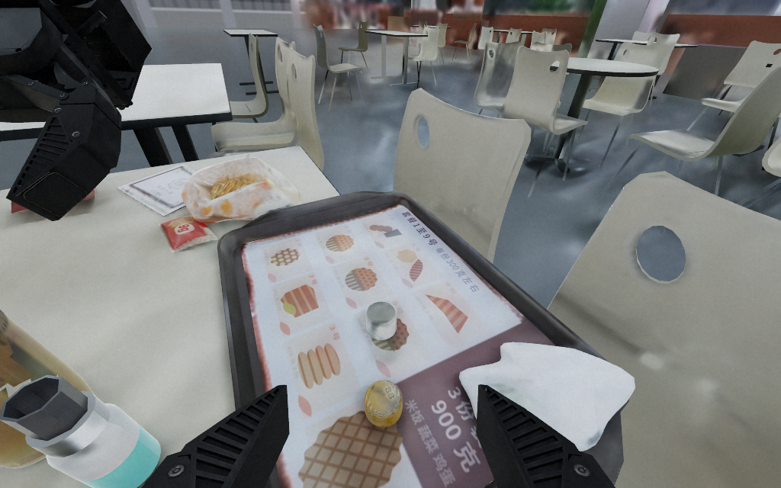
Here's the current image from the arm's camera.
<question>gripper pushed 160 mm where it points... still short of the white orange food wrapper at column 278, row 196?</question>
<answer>Yep</answer>
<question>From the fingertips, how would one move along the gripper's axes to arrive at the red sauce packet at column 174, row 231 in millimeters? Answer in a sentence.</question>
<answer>Along the gripper's own axes, the red sauce packet is offset from the fingertips by 308 mm left, 57 mm up and 279 mm forward.</answer>
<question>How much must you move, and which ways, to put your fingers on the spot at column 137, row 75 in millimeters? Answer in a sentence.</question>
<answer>Getting the fingertips onto the spot at column 137, row 75 requires moving 260 mm left, 232 mm up and 184 mm forward.</answer>
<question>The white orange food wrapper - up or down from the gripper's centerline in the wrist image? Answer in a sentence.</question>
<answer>To line up on the white orange food wrapper, the camera view shows the gripper should go up.</answer>
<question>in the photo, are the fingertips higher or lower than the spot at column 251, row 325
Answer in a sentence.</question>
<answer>In the photo, the fingertips appear lower than the spot at column 251, row 325.</answer>
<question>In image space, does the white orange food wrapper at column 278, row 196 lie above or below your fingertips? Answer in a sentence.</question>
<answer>In the photo, the white orange food wrapper at column 278, row 196 is above the fingertips.</answer>
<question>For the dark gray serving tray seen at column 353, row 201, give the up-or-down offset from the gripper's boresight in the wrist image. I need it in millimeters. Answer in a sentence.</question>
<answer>According to the wrist camera, the dark gray serving tray seen at column 353, row 201 sits relative to the claw's center line at 99 mm up.</answer>
